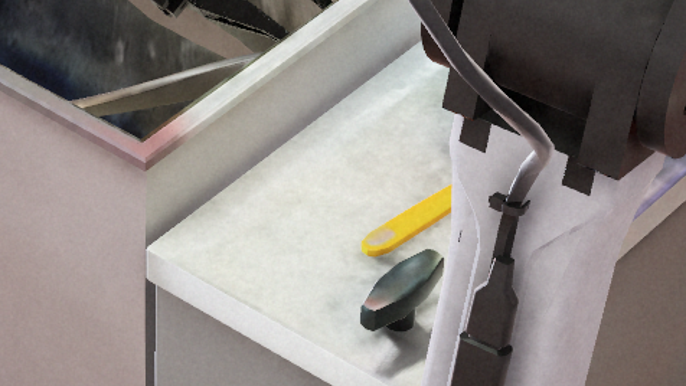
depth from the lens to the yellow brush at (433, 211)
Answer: ~1.36 meters
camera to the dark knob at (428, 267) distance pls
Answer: ~1.29 meters
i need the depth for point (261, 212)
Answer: ~1.36 meters
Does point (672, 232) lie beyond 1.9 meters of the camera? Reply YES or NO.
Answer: NO
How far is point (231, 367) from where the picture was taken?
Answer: ~1.35 meters
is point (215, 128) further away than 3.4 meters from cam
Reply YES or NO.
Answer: NO
